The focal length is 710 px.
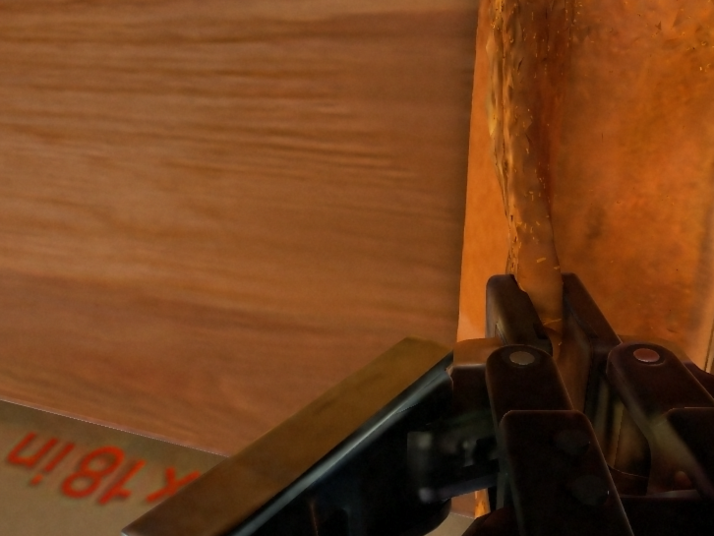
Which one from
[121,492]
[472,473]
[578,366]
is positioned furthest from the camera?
[121,492]

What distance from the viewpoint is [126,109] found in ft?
0.94

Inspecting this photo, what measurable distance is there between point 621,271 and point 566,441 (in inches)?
6.11

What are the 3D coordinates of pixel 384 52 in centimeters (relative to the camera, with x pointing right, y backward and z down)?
(0.9, -24.2, -7.3)

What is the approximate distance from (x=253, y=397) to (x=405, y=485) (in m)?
0.21

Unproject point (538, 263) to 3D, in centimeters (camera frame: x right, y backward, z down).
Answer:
(3.9, -15.1, -0.1)

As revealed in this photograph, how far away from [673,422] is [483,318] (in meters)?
0.14

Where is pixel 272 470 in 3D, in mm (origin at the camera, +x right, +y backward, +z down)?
(-11, -90, 26)

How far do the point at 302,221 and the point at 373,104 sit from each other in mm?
55

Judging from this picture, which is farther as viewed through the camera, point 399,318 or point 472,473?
point 399,318

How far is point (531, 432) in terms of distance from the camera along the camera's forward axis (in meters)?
0.09

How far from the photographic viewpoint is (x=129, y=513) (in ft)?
1.15

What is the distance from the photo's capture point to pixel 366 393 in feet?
0.35

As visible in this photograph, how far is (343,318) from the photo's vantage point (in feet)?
0.94

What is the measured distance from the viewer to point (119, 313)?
1.079ft

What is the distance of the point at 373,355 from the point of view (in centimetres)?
28.6

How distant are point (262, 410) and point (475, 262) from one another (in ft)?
0.43

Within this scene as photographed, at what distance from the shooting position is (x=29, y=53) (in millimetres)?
296

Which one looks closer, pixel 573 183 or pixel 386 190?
pixel 573 183

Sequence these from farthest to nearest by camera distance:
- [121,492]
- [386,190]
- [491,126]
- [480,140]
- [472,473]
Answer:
1. [121,492]
2. [386,190]
3. [480,140]
4. [491,126]
5. [472,473]

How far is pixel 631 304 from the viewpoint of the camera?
0.23m

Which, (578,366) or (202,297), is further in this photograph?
(202,297)

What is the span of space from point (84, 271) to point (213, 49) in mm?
127
